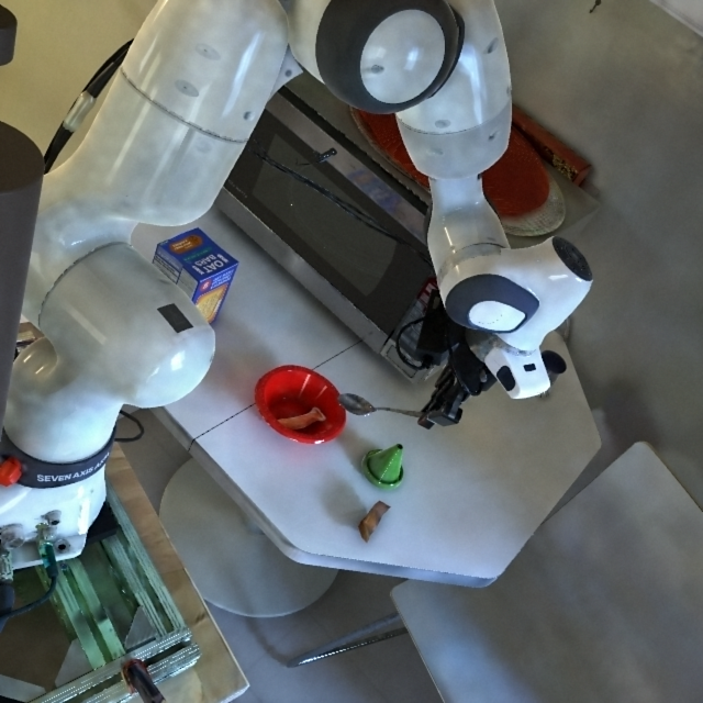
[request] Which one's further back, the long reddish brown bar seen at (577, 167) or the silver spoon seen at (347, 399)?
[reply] The long reddish brown bar.
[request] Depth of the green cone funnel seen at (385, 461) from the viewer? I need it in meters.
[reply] About 1.2 meters.
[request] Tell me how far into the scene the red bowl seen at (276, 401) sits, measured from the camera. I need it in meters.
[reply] About 1.2 meters.
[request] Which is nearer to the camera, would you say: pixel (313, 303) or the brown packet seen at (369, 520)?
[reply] The brown packet seen at (369, 520).
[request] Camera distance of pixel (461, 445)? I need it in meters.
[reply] About 1.3 meters.
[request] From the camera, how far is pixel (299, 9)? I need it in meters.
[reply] About 0.6 meters.
